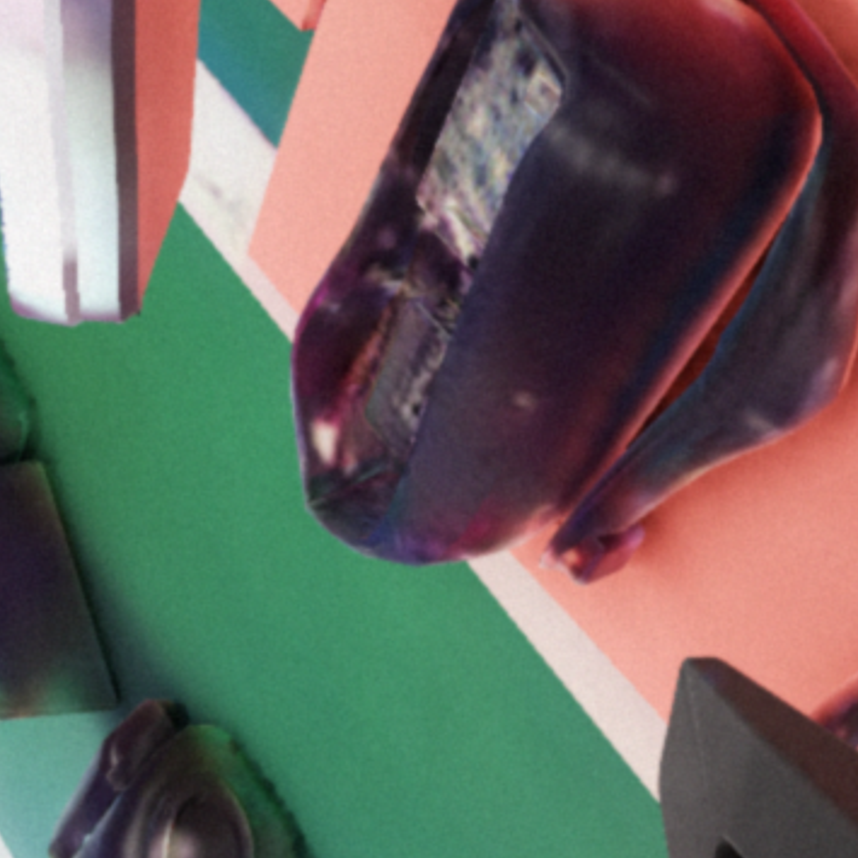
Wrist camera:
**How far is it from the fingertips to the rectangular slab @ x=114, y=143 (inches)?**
I estimate 2.9 in.

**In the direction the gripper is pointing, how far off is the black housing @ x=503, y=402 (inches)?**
Approximately 4.0 in.

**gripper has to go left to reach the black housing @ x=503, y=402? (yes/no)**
No.

